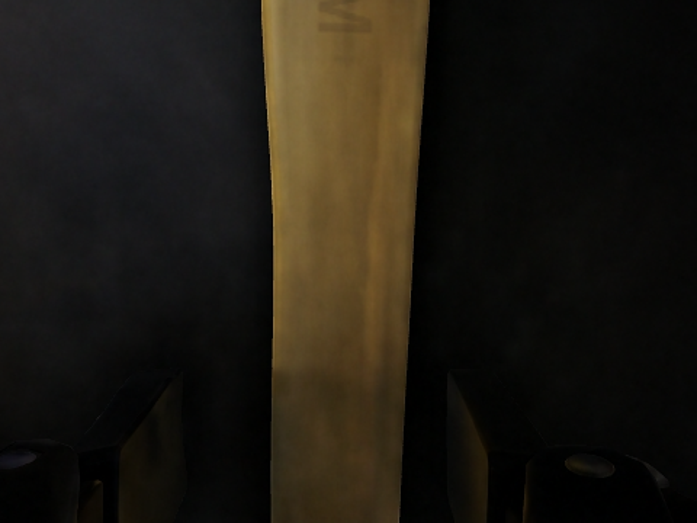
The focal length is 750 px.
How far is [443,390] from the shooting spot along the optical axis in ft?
0.42

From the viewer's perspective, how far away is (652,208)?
0.405ft

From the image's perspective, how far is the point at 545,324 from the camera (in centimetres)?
12.6

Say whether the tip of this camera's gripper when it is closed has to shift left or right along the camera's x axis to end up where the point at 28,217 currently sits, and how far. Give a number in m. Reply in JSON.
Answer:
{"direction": "left", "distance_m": 0.048}

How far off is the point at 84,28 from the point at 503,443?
3.56 inches

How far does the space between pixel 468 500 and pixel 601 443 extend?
4.0 cm

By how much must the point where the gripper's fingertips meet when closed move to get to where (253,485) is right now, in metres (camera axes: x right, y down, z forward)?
(-0.011, 0.012, 0.008)

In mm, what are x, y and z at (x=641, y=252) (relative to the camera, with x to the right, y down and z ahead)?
(48, -2, 124)

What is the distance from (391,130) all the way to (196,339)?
4.8 cm

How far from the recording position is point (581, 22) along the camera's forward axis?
0.394ft

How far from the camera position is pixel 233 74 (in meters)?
0.12

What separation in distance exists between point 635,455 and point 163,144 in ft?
0.31

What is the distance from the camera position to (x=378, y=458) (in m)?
0.12

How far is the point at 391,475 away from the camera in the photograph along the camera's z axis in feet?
0.39

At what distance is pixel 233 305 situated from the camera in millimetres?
125

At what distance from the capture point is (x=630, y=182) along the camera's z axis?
0.12 m

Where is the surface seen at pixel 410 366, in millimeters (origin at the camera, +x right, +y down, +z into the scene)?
(10, 18, 126)

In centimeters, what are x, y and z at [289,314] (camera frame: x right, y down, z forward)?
(-0.9, 0.8, 11.5)

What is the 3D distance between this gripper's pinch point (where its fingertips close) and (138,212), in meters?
0.04

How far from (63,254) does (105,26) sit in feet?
0.12

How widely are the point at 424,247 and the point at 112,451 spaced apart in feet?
0.20
